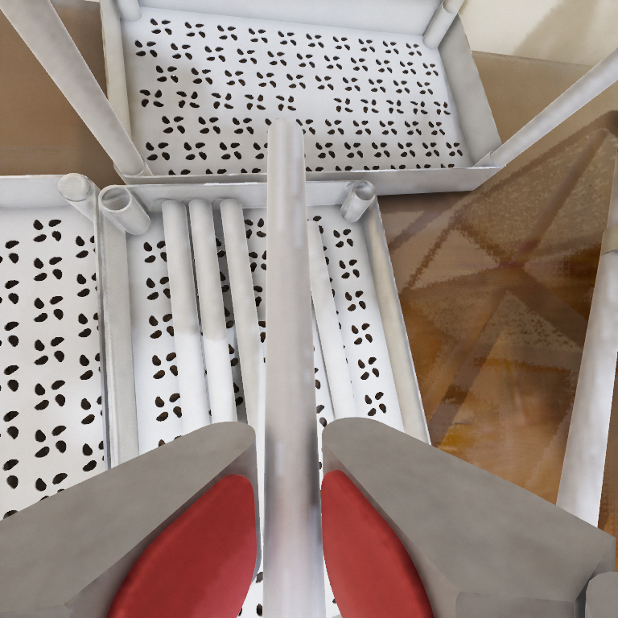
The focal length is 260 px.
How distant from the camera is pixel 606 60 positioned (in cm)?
15.9

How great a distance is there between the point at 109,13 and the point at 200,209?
174mm

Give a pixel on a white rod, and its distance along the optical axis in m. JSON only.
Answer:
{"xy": [300, 467], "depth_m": 0.069}

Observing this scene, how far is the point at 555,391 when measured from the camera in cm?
24.7

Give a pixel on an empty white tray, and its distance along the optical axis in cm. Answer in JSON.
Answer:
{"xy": [71, 201], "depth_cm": 16.0}

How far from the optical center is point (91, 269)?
183 mm

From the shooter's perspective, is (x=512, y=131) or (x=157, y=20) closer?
(x=157, y=20)

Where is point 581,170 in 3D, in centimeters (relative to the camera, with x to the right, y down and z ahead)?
(32.7, -16.7, 31.0)

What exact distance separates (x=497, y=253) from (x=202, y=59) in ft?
1.096

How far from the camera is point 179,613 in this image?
1.68 inches

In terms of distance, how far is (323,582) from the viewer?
6.5 centimetres

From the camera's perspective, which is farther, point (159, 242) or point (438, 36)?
point (438, 36)

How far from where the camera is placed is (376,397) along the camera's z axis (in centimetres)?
21.2

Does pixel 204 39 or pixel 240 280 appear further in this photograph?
pixel 204 39

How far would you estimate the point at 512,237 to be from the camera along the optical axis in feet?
0.888

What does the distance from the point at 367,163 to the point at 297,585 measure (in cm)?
28.1

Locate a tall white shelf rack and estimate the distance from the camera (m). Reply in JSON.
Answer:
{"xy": [40, 21], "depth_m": 0.094}

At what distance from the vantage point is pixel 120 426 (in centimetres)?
15.2

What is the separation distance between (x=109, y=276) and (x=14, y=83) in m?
0.189

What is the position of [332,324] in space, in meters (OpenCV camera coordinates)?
(0.018, 0.012, 0.195)
